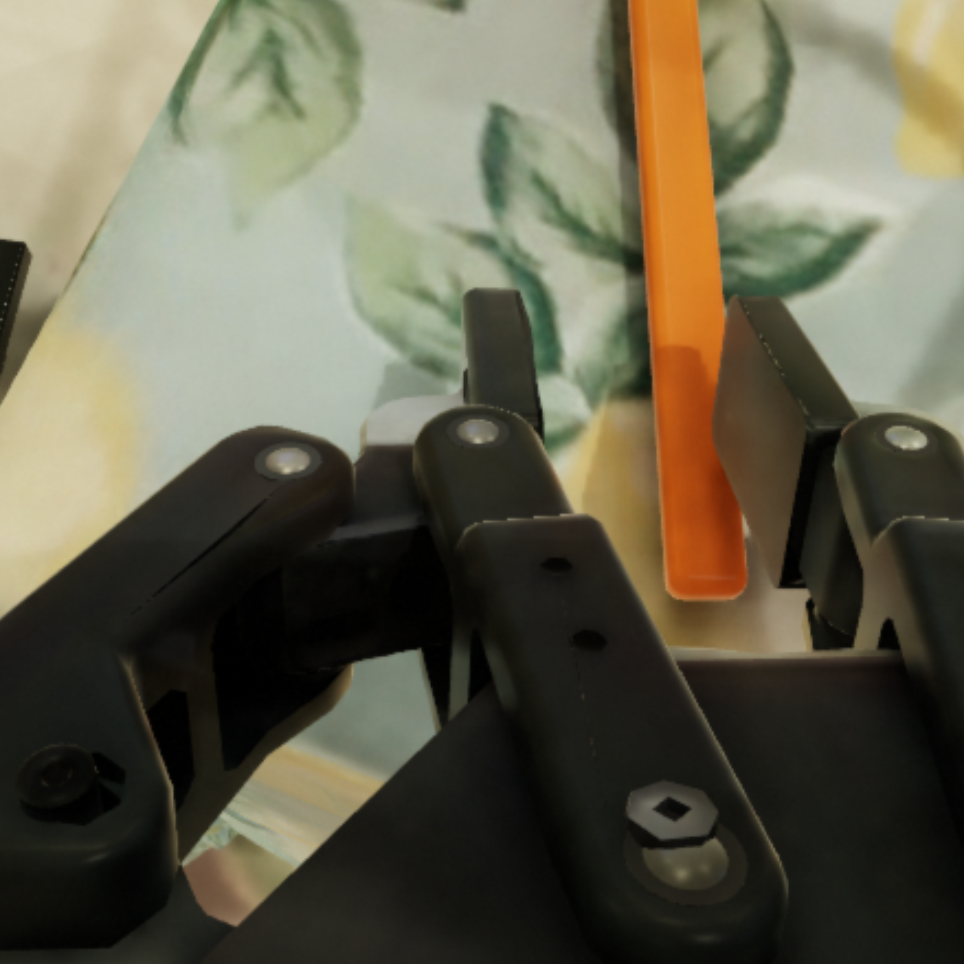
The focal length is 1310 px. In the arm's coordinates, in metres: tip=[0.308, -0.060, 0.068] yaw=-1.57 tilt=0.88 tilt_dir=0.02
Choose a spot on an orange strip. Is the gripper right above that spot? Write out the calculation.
Orange strip: pixel (686, 341)
Going straight down, the gripper lands at: (593, 427)
Error right in the picture ≈ 0.012 m
Error up in the picture ≈ 0.009 m
Picture right, in the arm's axes = (cos(yaw), sin(yaw)) = (cos(-1.57), sin(-1.57)) = (0.001, -1.000)
Picture up, in the arm's axes = (-sin(yaw), cos(yaw)) = (1.000, 0.001)
Move = error right * picture right + error up * picture up = 0.012 * (0.001, -1.000) + 0.009 * (1.000, 0.001) = (0.009, -0.012) m
Target = tip + move = (0.308, -0.060) + (0.009, -0.012) = (0.317, -0.072) m
Distance to move = sqrt(0.009^2 + (-0.012)^2) = 0.015 m
Lined up (within 0.02 m)? 0.015 < 0.02, so yes
